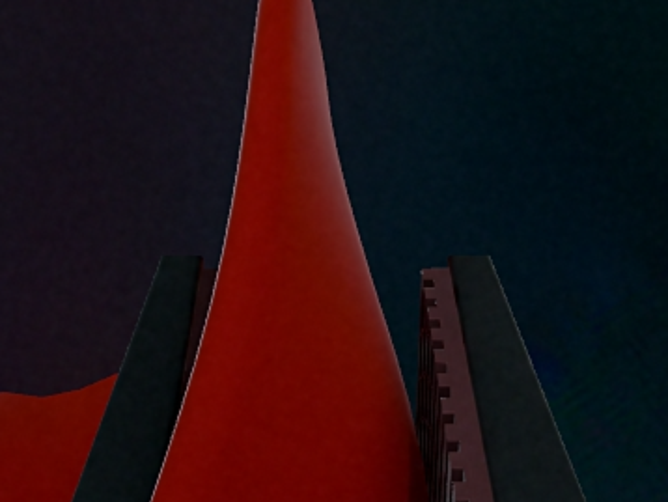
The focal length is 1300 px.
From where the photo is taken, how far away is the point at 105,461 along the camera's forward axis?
111 mm

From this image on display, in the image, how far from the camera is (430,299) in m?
0.137

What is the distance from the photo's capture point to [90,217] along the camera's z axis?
519 mm

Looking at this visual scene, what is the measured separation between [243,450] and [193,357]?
25mm

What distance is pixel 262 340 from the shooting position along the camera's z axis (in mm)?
109

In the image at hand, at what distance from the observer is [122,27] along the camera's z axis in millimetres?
525

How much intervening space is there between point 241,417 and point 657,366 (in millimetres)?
372

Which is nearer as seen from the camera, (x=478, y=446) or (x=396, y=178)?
(x=478, y=446)

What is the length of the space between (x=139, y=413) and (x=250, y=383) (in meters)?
0.016

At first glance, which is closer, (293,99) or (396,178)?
(293,99)

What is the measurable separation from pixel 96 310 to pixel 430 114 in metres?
0.152

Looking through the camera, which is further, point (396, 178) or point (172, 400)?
point (396, 178)

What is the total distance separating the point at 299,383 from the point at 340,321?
0.038 feet

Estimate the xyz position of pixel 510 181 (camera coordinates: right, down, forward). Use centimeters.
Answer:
(6.4, -2.5, 47.6)

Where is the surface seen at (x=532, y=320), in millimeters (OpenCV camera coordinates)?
(71, 25, 470)

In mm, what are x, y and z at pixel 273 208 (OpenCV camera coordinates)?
(-5, -4, 117)

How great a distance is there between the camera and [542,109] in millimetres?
475

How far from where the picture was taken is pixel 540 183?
473mm

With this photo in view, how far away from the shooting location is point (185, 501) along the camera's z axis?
9.8cm

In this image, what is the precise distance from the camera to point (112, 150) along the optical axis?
0.520 metres
